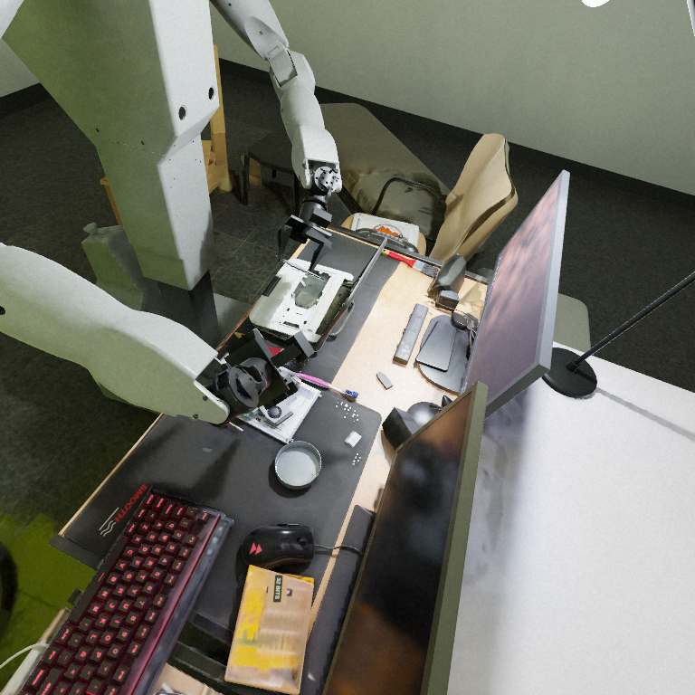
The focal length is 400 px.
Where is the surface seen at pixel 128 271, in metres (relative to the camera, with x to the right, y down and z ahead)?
(-0.693, -0.239, 1.263)

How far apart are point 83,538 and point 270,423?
0.36 meters

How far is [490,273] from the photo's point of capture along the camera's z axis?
1634 mm

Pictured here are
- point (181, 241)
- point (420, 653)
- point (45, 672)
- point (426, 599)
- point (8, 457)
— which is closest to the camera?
point (420, 653)

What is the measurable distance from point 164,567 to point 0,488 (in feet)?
3.73

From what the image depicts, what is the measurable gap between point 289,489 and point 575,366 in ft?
2.62

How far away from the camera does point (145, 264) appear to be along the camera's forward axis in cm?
114.5

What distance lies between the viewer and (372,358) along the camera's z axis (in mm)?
978

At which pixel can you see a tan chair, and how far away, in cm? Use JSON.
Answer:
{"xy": [479, 204], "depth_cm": 129.0}

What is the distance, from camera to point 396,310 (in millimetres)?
1087

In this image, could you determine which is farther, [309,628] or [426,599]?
[309,628]

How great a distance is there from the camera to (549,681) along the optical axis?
0.66m

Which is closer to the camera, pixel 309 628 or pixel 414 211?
pixel 309 628

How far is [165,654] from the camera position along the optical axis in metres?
0.55

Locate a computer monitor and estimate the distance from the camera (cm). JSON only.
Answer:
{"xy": [522, 293], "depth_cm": 77.9}

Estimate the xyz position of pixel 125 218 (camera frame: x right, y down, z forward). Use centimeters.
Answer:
(-56.5, -32.8, 101.7)

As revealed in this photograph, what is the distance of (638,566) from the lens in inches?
31.52

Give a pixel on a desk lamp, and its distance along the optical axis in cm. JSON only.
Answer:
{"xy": [571, 370], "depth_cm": 106.1}

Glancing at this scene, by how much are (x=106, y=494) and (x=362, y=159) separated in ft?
7.95

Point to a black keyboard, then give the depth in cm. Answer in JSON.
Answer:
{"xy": [139, 627], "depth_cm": 55.9}

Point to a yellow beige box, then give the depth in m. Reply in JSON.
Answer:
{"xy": [271, 616], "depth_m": 0.604}

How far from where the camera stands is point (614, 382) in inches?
43.24
